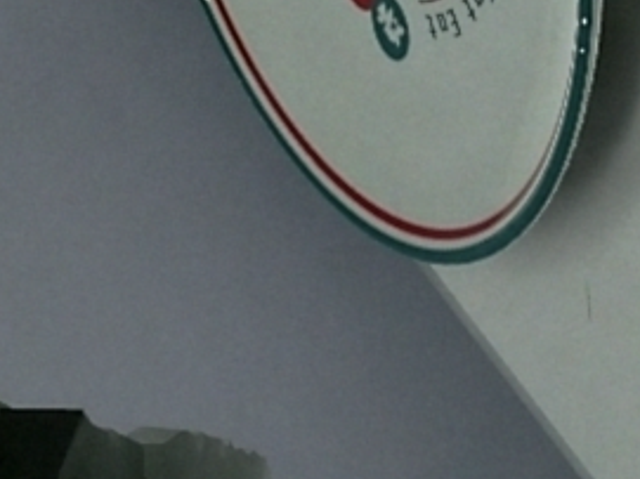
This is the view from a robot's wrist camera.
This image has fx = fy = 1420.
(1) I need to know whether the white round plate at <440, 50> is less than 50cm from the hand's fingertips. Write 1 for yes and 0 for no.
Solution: 1
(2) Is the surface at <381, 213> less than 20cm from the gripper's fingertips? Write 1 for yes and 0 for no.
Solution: 0
